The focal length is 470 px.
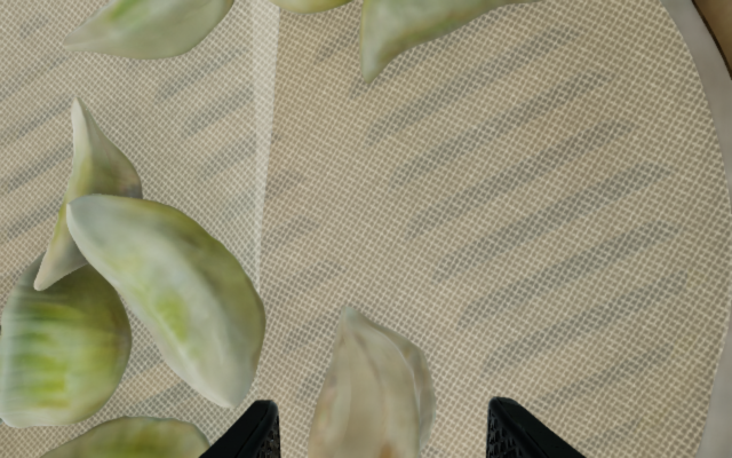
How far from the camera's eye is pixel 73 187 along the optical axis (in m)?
0.122

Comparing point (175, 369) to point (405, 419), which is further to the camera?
point (175, 369)

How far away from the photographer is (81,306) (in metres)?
0.125

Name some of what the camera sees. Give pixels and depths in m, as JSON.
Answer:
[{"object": "white dumpling", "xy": [358, 410], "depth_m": 0.111}, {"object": "pale green dumpling", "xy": [137, 242], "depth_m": 0.112}]

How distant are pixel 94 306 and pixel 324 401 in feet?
0.225

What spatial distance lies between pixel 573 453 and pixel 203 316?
8.4 centimetres

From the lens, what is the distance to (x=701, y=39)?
11.2 cm

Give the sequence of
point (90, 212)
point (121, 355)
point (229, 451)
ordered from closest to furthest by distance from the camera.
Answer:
point (229, 451) < point (90, 212) < point (121, 355)

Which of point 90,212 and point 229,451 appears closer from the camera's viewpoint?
point 229,451

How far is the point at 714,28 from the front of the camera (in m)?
0.113

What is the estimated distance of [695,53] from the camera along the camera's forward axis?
4.43 inches

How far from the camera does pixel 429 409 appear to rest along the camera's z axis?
11.7 cm

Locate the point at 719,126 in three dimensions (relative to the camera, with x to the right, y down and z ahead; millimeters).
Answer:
(84, -24, 110)

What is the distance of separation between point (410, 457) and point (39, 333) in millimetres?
98

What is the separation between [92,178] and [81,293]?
3.3 centimetres

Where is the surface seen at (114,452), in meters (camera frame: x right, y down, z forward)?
(-0.069, 0.062, 0.128)

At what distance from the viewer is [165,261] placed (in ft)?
0.372

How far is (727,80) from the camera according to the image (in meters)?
0.109
